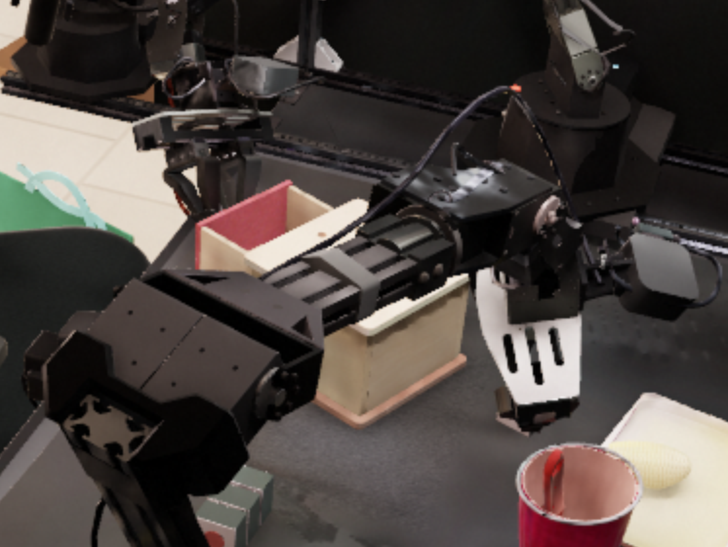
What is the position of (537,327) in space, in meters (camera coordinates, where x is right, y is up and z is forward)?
(0.114, -0.035, 1.213)

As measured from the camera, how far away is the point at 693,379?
169.7 cm

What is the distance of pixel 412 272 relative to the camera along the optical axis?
100.9 centimetres

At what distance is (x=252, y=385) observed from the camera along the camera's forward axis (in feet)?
2.83

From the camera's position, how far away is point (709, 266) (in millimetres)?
1861

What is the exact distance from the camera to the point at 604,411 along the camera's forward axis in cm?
164.7

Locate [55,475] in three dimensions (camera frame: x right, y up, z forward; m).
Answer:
(-0.248, -0.164, 1.521)

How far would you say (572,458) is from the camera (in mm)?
1428

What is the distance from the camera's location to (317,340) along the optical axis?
90.0 centimetres

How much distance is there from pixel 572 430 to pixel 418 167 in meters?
0.62

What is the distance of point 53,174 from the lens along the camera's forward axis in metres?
2.62

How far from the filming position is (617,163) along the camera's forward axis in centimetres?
189.1

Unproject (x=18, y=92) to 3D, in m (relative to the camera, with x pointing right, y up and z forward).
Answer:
(-0.367, 0.192, 2.037)
